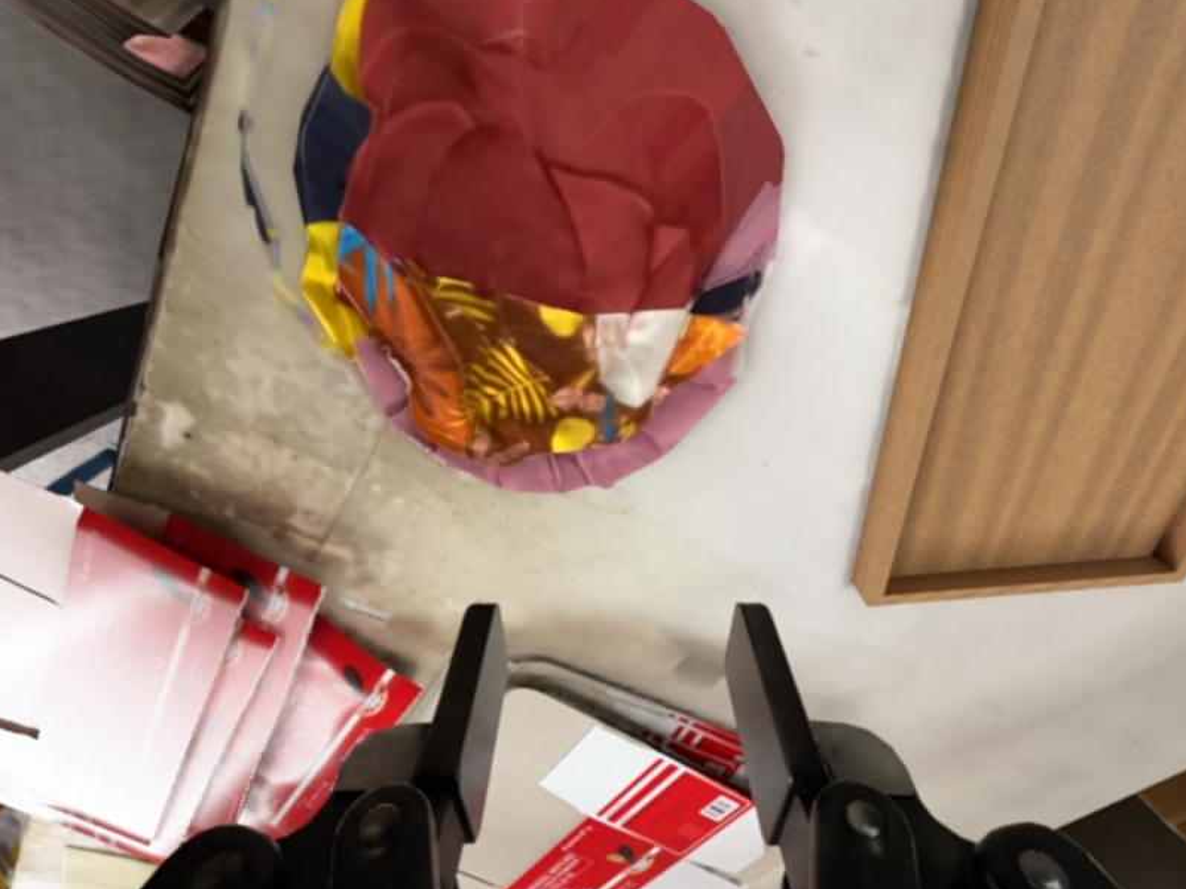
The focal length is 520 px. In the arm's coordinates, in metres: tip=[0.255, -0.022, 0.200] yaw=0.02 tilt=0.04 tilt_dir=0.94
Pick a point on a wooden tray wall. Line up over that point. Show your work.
Wooden tray wall: at (951, 260)
Going straight down, the gripper lands at: (602, 383)
Offset right in the picture ≈ 0.147 m
Offset up in the picture ≈ 0.054 m
Picture right, in the arm's axes = (cos(yaw), sin(yaw)) = (cos(0.02), sin(0.02)) = (1.000, 0.020)
Picture up, in the arm's axes = (-sin(yaw), cos(yaw)) = (-0.020, 1.000)
Move = offset right × picture right + offset up × picture up = 0.147 × (1.000, 0.020) + 0.054 × (-0.020, 1.000) = (0.146, 0.057) m
Target = tip + move = (0.255, -0.022) + (0.146, 0.057) = (0.401, 0.035) m
Length of the move = √(0.146² + 0.057²) = 0.157 m
Already lined up (within 0.02 m)? 0.157 ≥ 0.02, so no
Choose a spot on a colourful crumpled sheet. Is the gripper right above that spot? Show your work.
Colourful crumpled sheet: at (572, 237)
Going straight down, the gripper lands at: (602, 383)
Offset right in the picture ≈ -0.012 m
Offset up in the picture ≈ 0.062 m
Picture right, in the arm's axes = (cos(yaw), sin(yaw)) = (cos(0.02), sin(0.02)) = (1.000, 0.020)
Picture up, in the arm's axes = (-sin(yaw), cos(yaw)) = (-0.020, 1.000)
Move = offset right × picture right + offset up × picture up = -0.012 × (1.000, 0.020) + 0.062 × (-0.020, 1.000) = (-0.013, 0.062) m
Target = tip + move = (0.255, -0.022) + (-0.013, 0.062) = (0.242, 0.040) m
Length of the move = √((-0.013)² + 0.062²) = 0.063 m
Lined up (within 0.02 m)? 0.063 ≥ 0.02, so no
